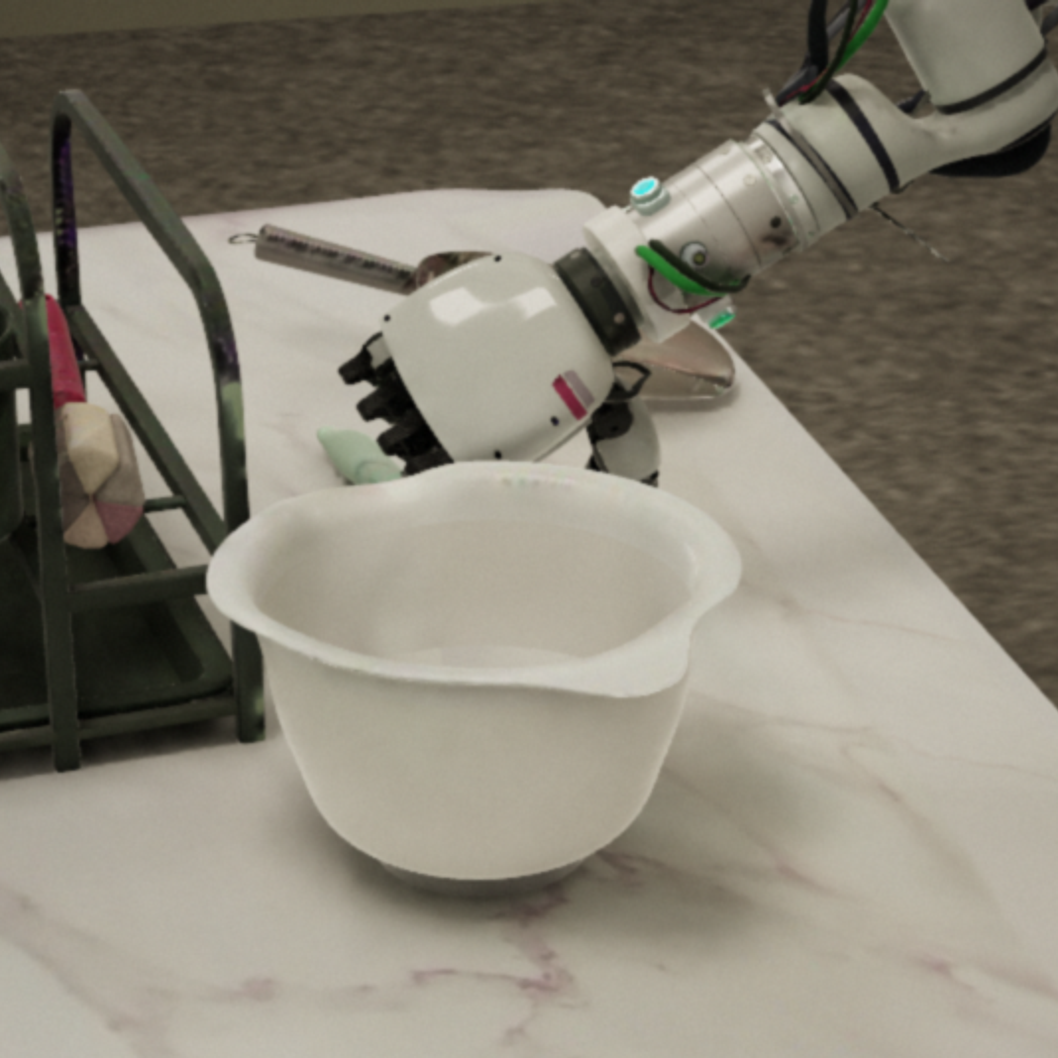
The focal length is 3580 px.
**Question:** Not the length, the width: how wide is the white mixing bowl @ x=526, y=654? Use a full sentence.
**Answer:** The true width of the white mixing bowl @ x=526, y=654 is 0.20 metres.

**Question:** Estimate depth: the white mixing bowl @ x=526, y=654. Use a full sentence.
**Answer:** The white mixing bowl @ x=526, y=654 sits 1.54 metres from the camera.

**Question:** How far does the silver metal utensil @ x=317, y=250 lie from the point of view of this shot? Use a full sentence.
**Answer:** Measured from the camera, the silver metal utensil @ x=317, y=250 is 1.96 metres away.

